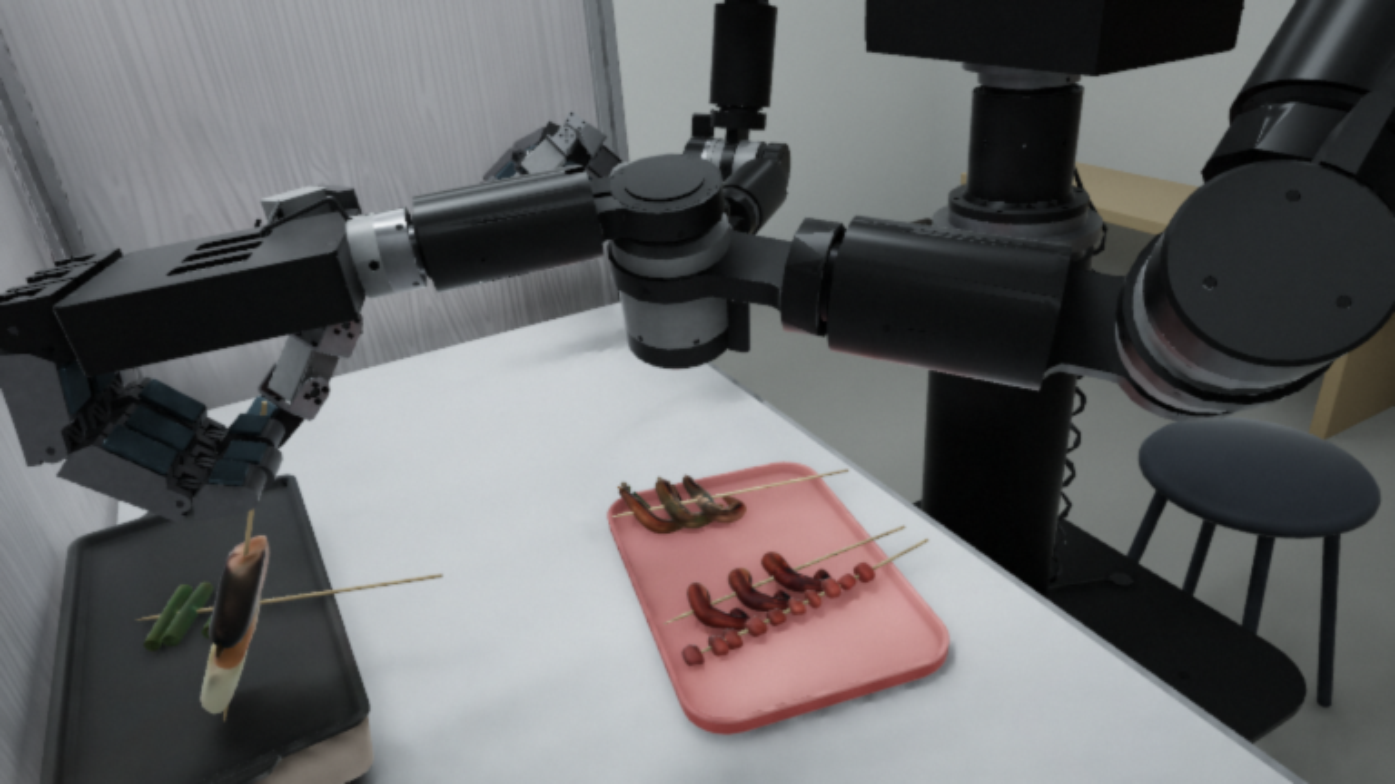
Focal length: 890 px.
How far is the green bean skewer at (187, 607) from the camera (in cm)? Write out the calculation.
Real size: about 6.4 cm
Edges: (143, 642), (212, 588)
Size in pixels = sqrt((212 - 143)^2 + (642 - 588)^2) = 88 px
Depth = focal length * real size / size in pixels = 890 * 6.4 / 88 = 64.7 cm
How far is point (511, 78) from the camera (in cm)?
122.8
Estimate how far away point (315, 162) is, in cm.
115.0
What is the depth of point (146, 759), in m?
0.566
